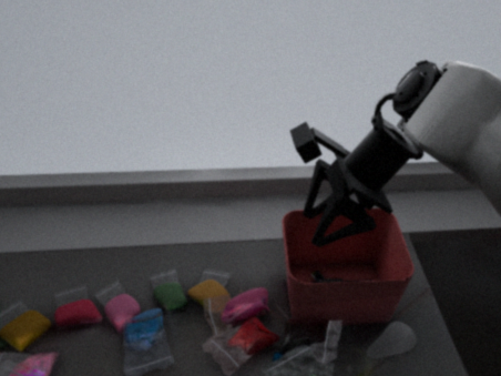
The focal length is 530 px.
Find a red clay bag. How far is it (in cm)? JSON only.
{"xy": [254, 335], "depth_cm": 71.0}
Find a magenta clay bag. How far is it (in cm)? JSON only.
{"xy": [224, 311], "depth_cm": 73.8}
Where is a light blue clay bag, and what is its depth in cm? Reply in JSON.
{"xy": [143, 346], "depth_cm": 69.7}
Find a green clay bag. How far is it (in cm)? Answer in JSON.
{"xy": [172, 300], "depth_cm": 75.7}
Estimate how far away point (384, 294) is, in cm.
70.3
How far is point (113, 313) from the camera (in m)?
0.731
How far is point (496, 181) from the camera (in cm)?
40.6
